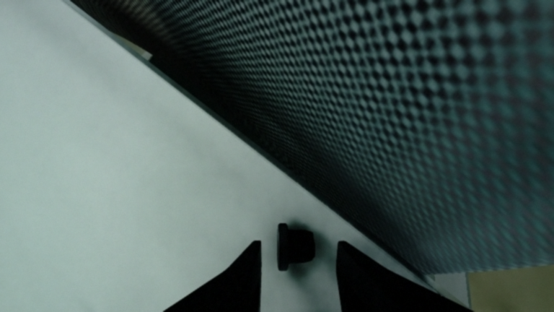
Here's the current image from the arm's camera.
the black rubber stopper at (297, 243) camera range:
0.127 m
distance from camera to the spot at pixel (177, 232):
0.157 m
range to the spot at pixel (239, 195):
0.150 m
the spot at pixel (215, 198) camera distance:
0.153 m
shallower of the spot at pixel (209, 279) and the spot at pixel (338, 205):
the spot at pixel (209, 279)
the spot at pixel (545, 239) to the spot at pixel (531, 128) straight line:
0.028 m
